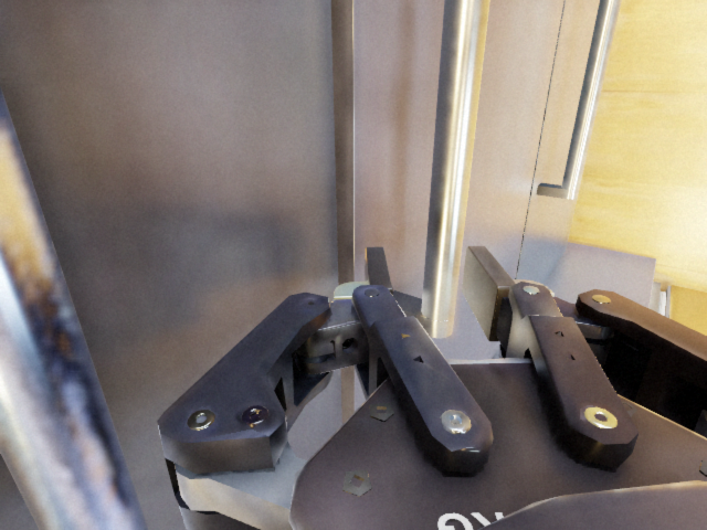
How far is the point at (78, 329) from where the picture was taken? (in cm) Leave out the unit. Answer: 6.9
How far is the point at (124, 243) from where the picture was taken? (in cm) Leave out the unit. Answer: 10.5
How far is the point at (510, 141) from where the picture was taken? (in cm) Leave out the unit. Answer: 32.6
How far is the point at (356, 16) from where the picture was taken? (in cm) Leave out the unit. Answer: 14.5
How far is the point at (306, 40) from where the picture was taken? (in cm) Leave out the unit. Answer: 13.9
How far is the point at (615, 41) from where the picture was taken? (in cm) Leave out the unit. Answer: 64.5
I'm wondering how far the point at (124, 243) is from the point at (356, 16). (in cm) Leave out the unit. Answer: 10.8
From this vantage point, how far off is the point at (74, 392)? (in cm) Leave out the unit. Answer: 6.8
